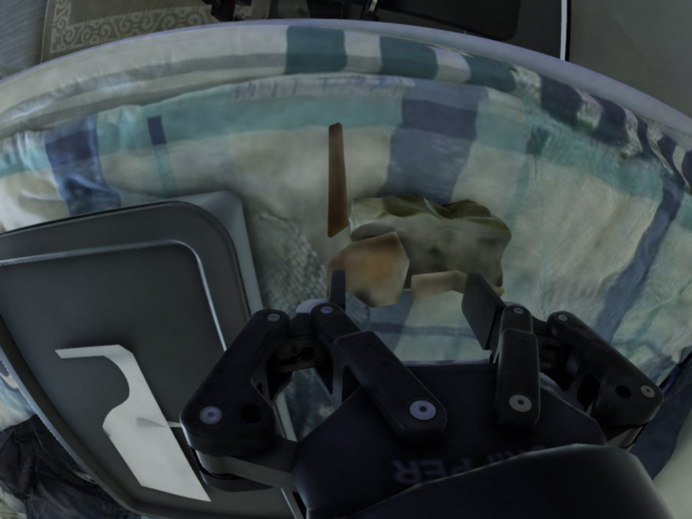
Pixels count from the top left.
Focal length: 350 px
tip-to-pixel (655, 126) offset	31.1 cm to the right / 11.6 cm up / 14.1 cm forward
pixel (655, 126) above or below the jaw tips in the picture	Above
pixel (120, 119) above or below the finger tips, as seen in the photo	Above
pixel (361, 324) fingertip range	15.8 cm
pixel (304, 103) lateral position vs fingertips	5.9 cm to the left
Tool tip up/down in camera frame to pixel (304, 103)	Up
